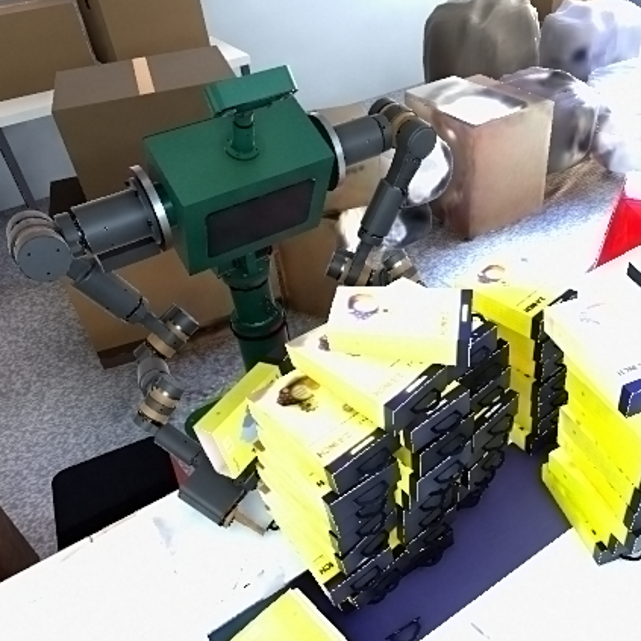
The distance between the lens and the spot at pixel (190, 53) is 244 cm.
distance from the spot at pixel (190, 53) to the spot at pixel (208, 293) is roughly 91 cm
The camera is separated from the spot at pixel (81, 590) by 103 cm.
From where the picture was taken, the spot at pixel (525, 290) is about 102 cm away.
